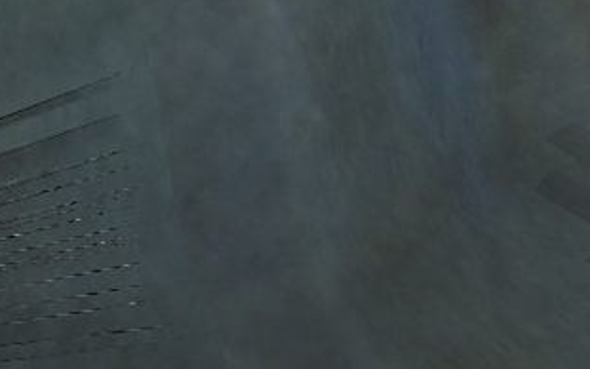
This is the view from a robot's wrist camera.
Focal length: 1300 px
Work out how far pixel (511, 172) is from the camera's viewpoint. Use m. About 0.11 meters.
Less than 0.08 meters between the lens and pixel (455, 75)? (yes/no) No.
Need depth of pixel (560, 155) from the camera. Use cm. About 11 centimeters.
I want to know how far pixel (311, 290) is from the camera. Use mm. About 77 millimeters.
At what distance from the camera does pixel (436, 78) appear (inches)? About 4 inches.
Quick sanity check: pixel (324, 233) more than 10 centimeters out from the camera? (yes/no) No.
